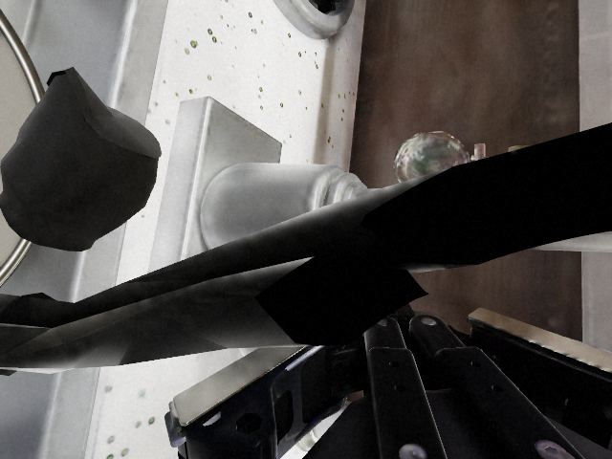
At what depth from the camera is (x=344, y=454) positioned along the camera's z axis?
73 mm

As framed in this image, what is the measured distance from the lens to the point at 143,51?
134 millimetres

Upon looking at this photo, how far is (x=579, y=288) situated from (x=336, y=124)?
183 millimetres

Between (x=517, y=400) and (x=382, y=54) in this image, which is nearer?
(x=517, y=400)

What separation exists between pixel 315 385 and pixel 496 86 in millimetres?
230

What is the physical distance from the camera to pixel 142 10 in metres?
0.133

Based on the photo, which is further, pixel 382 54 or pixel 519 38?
pixel 382 54

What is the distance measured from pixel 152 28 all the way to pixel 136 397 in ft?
0.465

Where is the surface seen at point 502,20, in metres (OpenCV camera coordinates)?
(0.135, -0.144, 0.244)

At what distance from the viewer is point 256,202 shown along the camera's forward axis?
122 mm

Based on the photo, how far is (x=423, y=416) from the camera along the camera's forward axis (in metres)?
0.074

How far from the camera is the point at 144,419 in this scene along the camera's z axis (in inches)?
5.44

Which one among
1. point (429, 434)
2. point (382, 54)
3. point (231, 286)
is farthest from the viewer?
point (382, 54)

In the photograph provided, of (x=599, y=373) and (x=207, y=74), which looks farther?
(x=207, y=74)

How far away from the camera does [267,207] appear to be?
120 mm

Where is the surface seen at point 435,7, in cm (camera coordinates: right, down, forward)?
(10.0, -17.2, 27.4)

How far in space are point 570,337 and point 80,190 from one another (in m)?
0.235

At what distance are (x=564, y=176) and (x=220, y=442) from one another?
80 millimetres

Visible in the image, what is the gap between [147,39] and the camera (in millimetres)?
135

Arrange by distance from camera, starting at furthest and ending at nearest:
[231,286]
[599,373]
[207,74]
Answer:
[207,74]
[599,373]
[231,286]

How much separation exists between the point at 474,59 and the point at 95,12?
0.232m

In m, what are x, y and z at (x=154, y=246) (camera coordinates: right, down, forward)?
(-0.060, 0.007, 0.139)

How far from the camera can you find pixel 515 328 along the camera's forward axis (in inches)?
4.25
